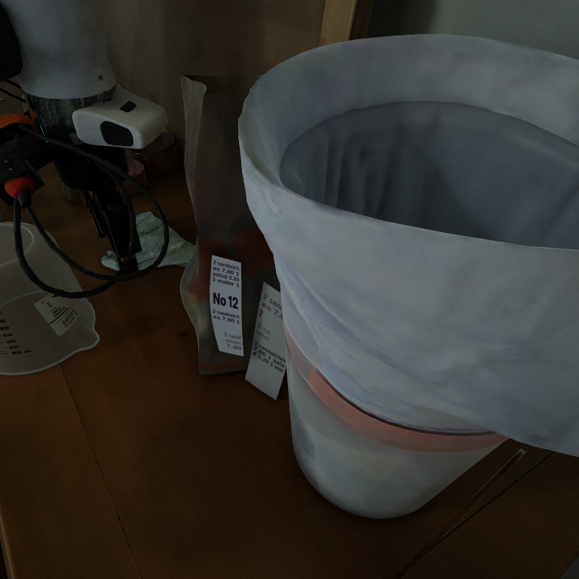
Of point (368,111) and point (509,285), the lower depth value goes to point (509,285).
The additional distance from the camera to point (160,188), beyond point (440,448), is 51.0 cm.
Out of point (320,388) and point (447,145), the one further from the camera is point (447,145).
